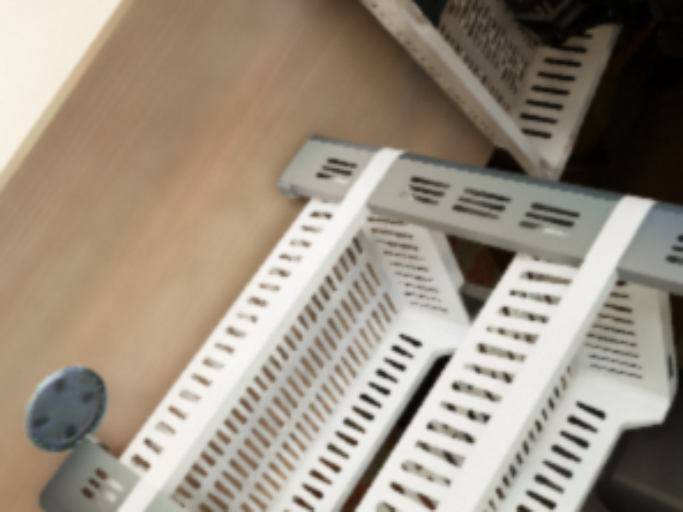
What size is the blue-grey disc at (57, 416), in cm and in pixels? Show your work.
Real size ≈ 7.2 cm
Edges: (32, 442), (99, 375)
Size in pixels = √((99 − 32)² + (442 − 375)²) = 95 px
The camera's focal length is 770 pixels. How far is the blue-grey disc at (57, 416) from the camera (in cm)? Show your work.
Depth = focal length × real size / size in pixels = 770 × 7.2 / 95 = 58.4 cm
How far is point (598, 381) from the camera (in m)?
0.731
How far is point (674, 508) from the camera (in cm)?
76.6
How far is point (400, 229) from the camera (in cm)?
73.5
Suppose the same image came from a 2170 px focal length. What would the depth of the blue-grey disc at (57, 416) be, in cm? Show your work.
Depth = focal length × real size / size in pixels = 2170 × 7.2 / 95 = 164.5 cm
